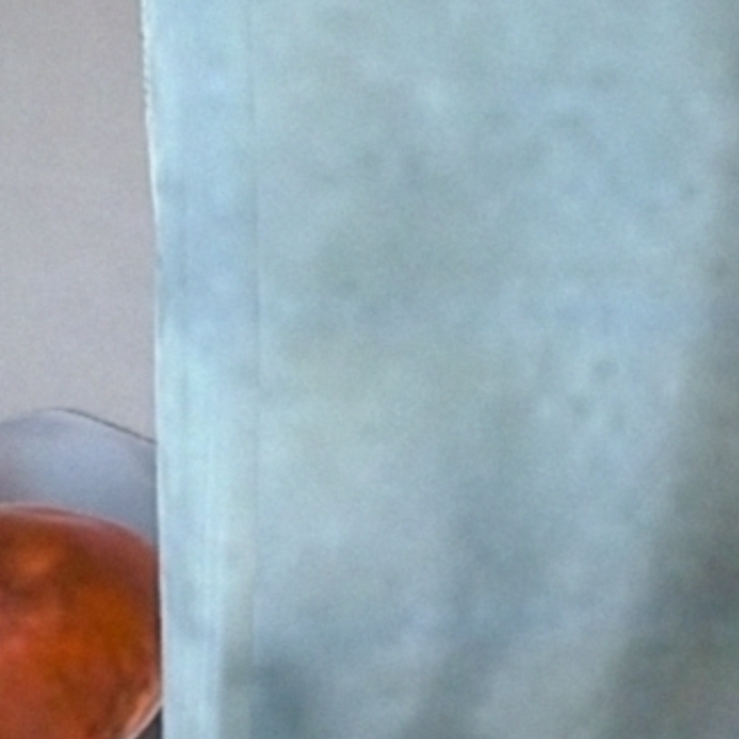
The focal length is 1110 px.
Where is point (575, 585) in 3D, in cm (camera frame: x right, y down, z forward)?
(1.9, 2.0, 10.1)

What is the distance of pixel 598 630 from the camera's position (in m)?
0.102

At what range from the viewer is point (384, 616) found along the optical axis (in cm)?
9.8

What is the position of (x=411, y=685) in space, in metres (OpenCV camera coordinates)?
(0.004, 0.029, 0.099)

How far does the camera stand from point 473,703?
0.100 m

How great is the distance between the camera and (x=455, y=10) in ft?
0.298

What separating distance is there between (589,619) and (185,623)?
3.7 cm

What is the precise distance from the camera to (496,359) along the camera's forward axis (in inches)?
3.76

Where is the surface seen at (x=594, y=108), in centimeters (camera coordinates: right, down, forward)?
(1.9, -2.1, 9.2)

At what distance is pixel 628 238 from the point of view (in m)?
0.095

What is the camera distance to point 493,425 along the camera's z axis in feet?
0.317

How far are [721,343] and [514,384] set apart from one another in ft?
0.064

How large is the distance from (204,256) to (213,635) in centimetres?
3.2

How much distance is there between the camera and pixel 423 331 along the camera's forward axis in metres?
0.095

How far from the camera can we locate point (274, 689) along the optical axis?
0.315 feet
